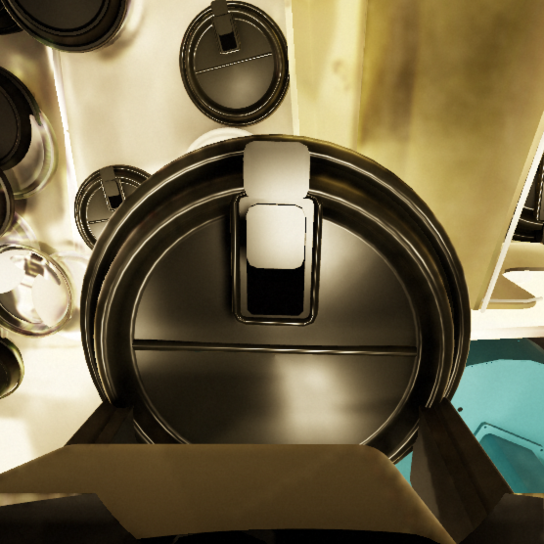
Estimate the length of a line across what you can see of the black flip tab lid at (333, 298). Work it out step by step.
Real span ≈ 8.5 cm
Edges: (83, 278), (471, 309)
Span in pixels = √((471 − 83)² + (309 − 278)²) = 389 px
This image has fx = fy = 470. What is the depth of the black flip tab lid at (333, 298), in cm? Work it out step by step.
Distance = focal length × real span ÷ span in pixels = 470 × 8.5 ÷ 389 = 10.3 cm
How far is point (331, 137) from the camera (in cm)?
38.9
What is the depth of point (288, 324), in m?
0.10
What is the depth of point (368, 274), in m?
0.10
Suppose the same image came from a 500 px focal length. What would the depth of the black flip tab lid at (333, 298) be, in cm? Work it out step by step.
Distance = focal length × real span ÷ span in pixels = 500 × 8.5 ÷ 389 = 10.9 cm
